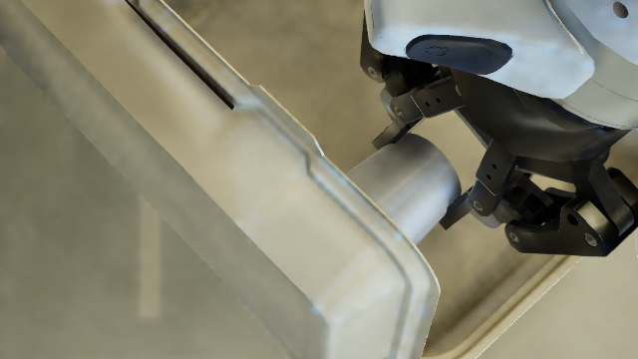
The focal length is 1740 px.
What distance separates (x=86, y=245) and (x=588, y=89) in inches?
11.16

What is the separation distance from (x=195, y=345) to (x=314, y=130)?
111 mm

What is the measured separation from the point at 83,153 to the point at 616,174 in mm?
243

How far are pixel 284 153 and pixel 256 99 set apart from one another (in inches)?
0.77

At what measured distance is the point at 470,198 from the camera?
2.274 feet

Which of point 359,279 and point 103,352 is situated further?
point 103,352

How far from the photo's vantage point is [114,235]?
2.460ft

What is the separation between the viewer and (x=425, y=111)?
26.37 inches

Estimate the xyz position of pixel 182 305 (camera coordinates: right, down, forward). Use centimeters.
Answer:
(-5.8, 5.4, 74.0)

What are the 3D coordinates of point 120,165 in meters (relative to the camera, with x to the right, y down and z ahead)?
(-0.076, -0.005, 0.663)

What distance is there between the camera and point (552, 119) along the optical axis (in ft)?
1.898

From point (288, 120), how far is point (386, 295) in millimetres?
65

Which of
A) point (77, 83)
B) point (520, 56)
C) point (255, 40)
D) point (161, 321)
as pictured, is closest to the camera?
point (520, 56)

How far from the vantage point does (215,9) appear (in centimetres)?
78.9

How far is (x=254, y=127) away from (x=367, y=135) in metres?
0.211

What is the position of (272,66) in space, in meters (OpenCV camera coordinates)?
(-0.021, -0.051, 0.780)

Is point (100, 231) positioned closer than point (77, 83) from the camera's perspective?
No

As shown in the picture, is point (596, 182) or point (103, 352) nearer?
point (596, 182)

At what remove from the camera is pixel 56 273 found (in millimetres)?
742

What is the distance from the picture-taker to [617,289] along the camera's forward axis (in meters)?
0.752

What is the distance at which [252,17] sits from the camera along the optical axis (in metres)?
0.789

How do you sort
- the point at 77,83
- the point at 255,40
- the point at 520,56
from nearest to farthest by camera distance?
the point at 520,56
the point at 77,83
the point at 255,40

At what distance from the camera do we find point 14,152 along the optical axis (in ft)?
2.500
